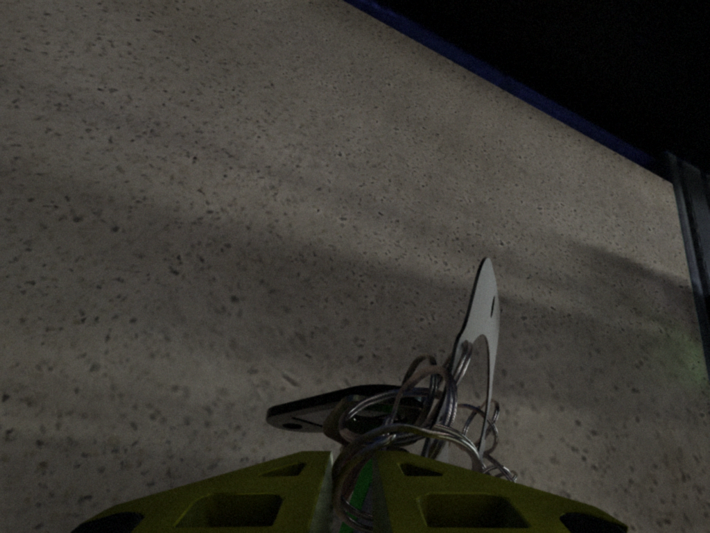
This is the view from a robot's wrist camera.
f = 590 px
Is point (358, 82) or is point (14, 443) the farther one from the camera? My answer is point (358, 82).
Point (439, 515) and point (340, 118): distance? The distance is about 385 millimetres.
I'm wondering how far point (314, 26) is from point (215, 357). It comes to 355 millimetres.
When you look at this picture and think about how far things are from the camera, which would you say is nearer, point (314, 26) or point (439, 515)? That's point (439, 515).
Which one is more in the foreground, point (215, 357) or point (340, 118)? Going with point (215, 357).
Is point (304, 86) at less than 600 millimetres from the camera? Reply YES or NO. YES
